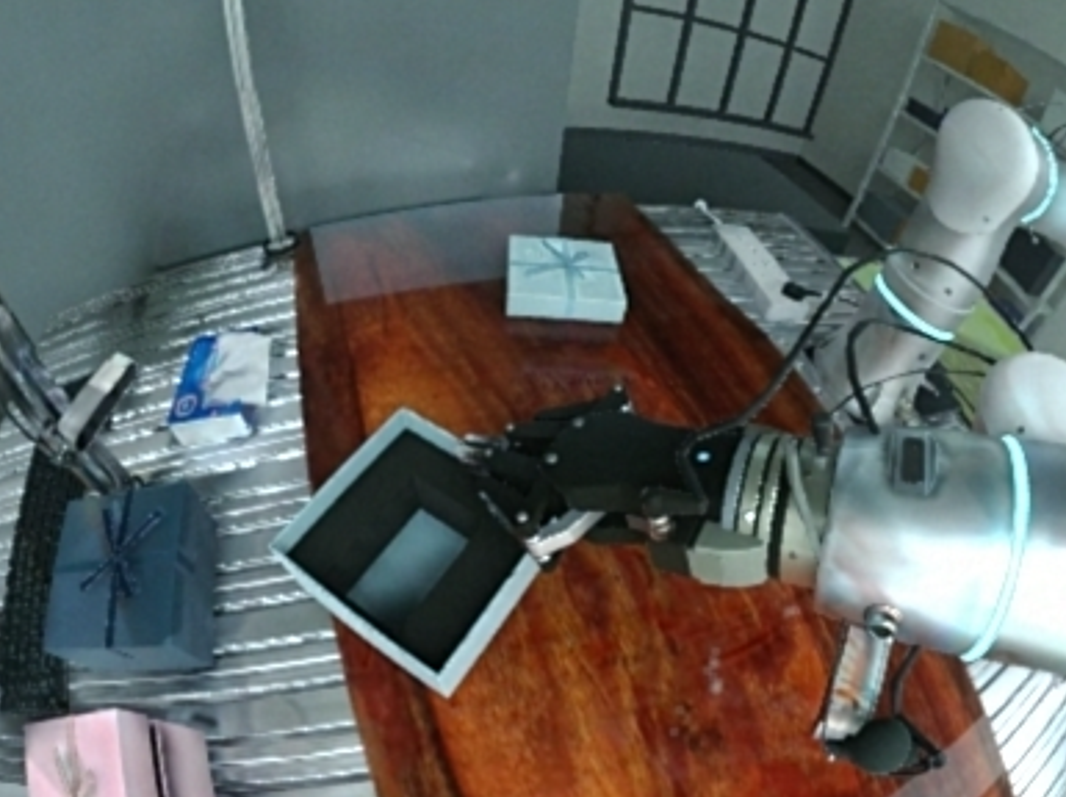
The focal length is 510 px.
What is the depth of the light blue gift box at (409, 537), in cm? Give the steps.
Actual size ≈ 15.6 cm
Edges: (335, 476), (506, 616)
Size in pixels = √((506 − 335)² + (616 − 476)²) = 221 px
Depth = focal length × actual size / size in pixels = 510 × 15.6 / 221 = 36.0 cm
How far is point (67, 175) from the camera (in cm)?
45.9
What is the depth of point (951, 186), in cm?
32.1
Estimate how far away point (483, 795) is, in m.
0.332
